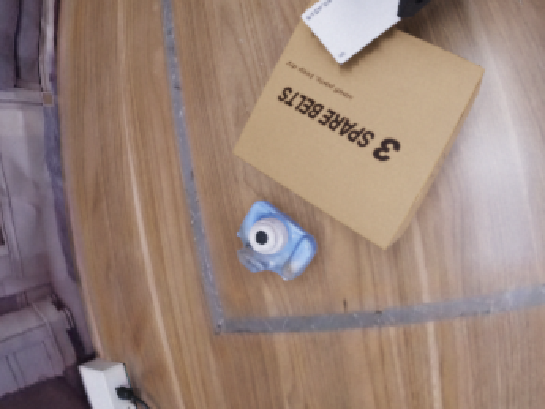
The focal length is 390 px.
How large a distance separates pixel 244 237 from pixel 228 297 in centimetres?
8.8

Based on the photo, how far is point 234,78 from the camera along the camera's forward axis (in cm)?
42.9

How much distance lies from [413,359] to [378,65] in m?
0.276

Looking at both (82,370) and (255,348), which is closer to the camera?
(255,348)

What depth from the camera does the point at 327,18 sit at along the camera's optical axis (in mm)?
264

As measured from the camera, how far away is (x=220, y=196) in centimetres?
44.4

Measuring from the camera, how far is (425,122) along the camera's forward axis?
0.839ft

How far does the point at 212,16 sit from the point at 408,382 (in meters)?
0.472

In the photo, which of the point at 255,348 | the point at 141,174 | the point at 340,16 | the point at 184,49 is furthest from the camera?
the point at 141,174

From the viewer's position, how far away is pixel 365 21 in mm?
251

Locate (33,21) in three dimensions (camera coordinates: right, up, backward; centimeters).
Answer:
(-42.5, 31.3, -54.9)

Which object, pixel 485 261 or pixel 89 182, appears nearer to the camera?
pixel 485 261

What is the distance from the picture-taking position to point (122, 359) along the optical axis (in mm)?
547

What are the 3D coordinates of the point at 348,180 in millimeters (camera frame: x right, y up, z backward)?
(55, 17, -283)

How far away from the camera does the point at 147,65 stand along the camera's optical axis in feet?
1.616

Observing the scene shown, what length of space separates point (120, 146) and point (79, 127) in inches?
4.46

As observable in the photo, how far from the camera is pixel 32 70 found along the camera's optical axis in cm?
55.6
